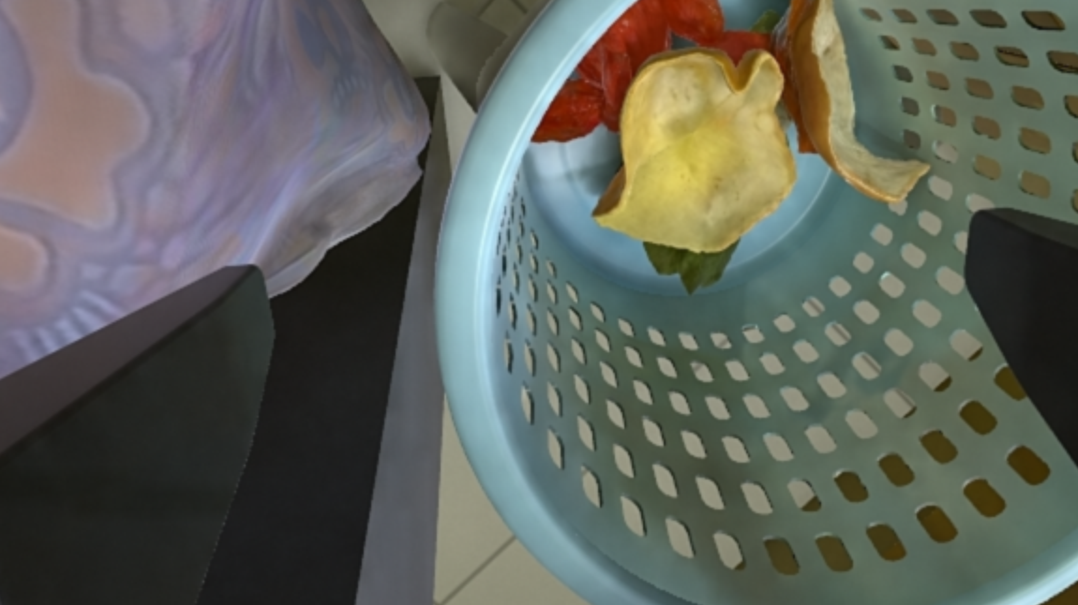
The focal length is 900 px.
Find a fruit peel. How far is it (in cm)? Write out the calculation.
Location: (713, 124)
Endpoints: (619, 122), (796, 172)
Size in the image = √((796 − 619)² + (172 − 122)²) = 184 px
Physical size ≈ 9.2 cm
Depth = focal length × physical size ÷ size in the image = 900 × 9.2 ÷ 184 = 45.0 cm
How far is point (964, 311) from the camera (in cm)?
42.2
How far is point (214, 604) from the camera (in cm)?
26.1
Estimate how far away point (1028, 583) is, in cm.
32.3
